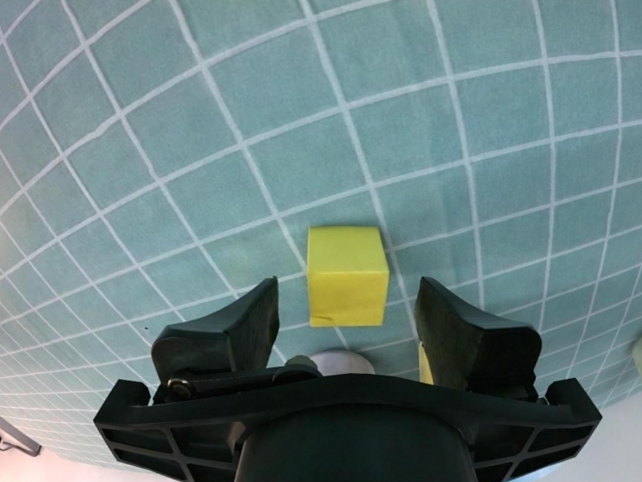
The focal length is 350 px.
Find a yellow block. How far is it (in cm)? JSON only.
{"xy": [334, 282], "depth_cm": 14.5}
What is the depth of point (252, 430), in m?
0.068
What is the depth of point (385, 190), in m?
0.158
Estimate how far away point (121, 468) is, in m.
0.489
